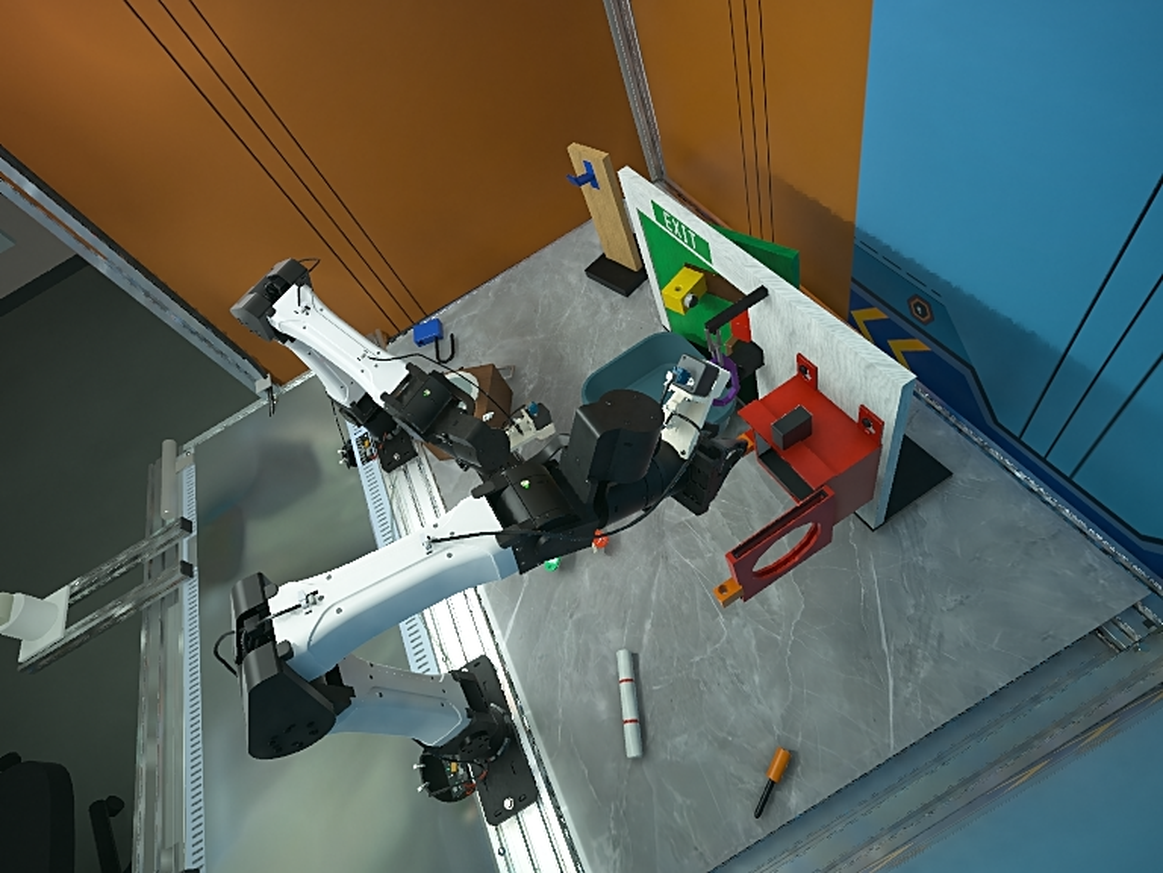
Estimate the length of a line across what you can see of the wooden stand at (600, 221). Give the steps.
Actual size ≈ 27.9 cm
Endpoints: (578, 144), (622, 295)
Size in the image = √((622 - 578)² + (295 - 144)²) = 157 px
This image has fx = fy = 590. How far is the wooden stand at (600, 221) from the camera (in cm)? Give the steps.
Distance from the camera = focal length · actual size / size in the image = 590 · 27.9 / 157 = 104.8 cm
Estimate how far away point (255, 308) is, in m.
0.74
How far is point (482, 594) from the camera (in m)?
0.92
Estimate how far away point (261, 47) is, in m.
0.94
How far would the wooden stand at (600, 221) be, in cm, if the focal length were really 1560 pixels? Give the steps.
Distance from the camera = focal length · actual size / size in the image = 1560 · 27.9 / 157 = 277.2 cm
